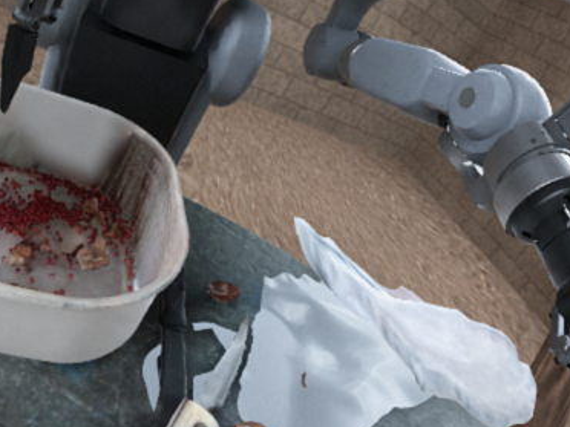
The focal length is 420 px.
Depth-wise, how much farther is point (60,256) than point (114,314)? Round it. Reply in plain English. Estimated 8 cm.
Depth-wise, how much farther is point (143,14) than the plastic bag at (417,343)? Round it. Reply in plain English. Estimated 7 cm.
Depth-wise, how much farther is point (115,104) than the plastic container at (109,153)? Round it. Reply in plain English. Estimated 10 cm.
